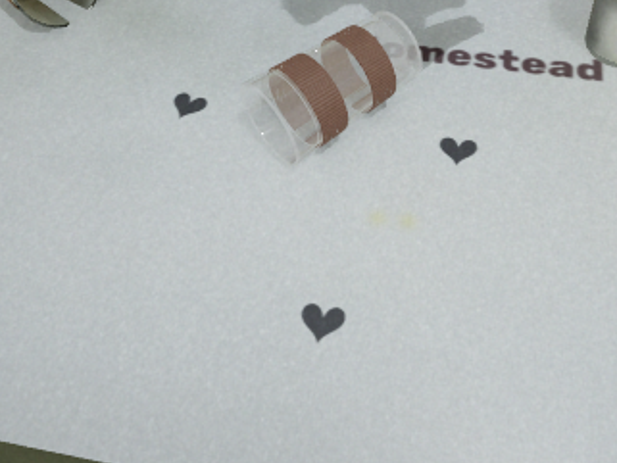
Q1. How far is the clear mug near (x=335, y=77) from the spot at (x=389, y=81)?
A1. About 1.8 in

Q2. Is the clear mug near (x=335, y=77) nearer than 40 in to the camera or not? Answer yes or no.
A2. Yes

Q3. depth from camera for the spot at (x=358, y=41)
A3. About 17.3 in

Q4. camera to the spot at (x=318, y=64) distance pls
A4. About 16.9 in

